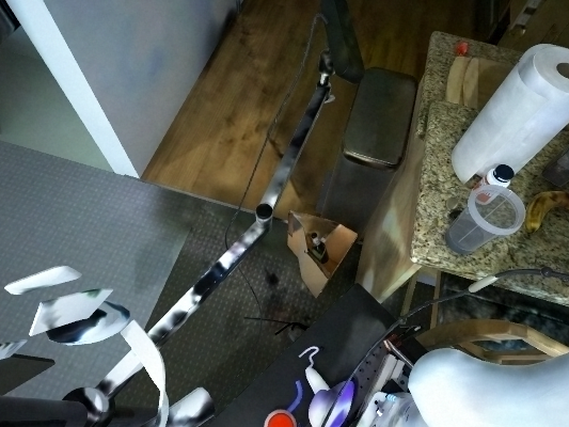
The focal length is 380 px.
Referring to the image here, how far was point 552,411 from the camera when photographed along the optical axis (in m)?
0.394

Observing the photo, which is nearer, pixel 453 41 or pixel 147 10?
pixel 453 41

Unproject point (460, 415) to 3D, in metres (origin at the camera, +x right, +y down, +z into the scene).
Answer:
(0.223, 0.256, 0.468)

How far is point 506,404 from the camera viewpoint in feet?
1.425

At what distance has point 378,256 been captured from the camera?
1358mm

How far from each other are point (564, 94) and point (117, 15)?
4.960ft

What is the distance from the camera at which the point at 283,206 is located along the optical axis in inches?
77.07

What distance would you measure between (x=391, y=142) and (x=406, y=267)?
55.0 centimetres

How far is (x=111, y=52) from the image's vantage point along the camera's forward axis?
59.06 inches

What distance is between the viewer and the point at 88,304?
49.2cm

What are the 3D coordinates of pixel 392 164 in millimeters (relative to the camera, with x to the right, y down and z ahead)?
(372, -167, 1282)

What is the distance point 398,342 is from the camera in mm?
910

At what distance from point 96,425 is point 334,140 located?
1.948 metres

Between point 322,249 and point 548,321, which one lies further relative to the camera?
point 322,249

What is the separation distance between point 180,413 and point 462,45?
1390 mm

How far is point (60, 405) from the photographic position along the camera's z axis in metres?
0.360

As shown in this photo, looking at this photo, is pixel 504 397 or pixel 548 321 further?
pixel 548 321
